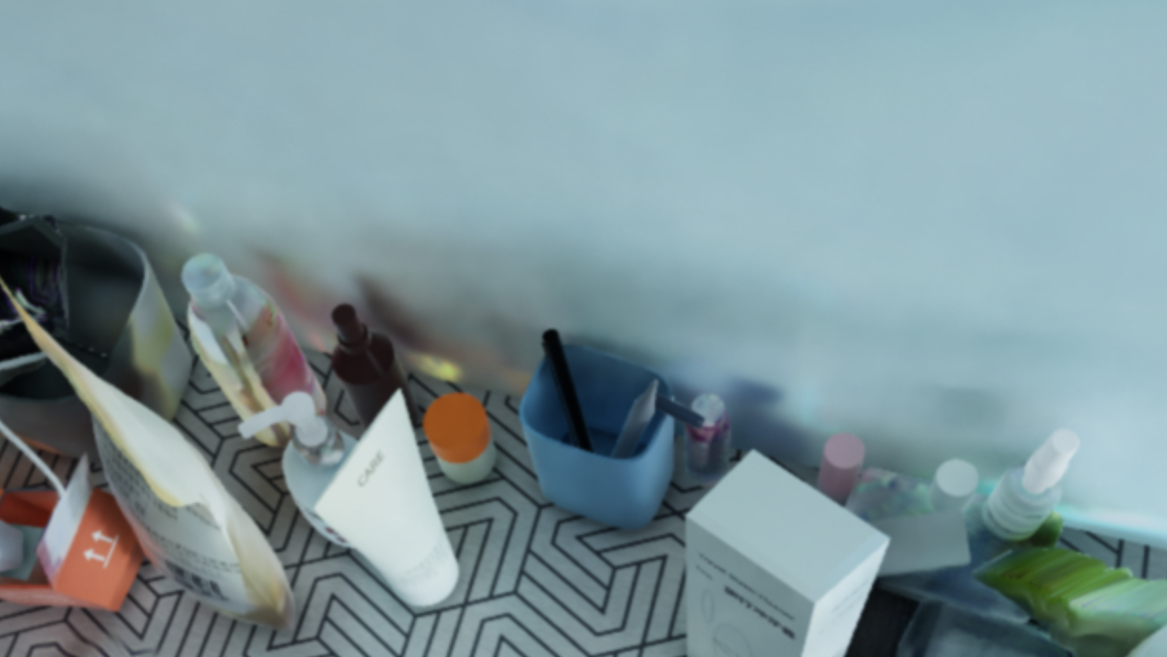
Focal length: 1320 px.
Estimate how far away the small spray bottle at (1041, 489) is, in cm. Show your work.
True size ≈ 3.0 cm
Edge pixels: (1011, 466), (1058, 503)
Size in the image = √((1058 - 1011)² + (503 - 466)²) = 60 px
Depth = focal length · true size / size in the image = 1320 · 3.0 / 60 = 66.0 cm
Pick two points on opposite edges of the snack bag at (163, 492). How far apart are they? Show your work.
True size ≈ 24.2 cm
Edge pixels: (7, 296), (271, 628)
Size in the image = √((271 - 7)² + (628 - 296)²) = 424 px
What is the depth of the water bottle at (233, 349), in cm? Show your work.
True size ≈ 5.2 cm
Edge pixels: (205, 365), (285, 321)
Size in the image = √((285 - 205)² + (365 - 321)²) = 91 px
Depth = focal length · true size / size in the image = 1320 · 5.2 / 91 = 75.4 cm
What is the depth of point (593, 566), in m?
0.791
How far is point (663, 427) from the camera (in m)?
0.715
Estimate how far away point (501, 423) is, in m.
0.840
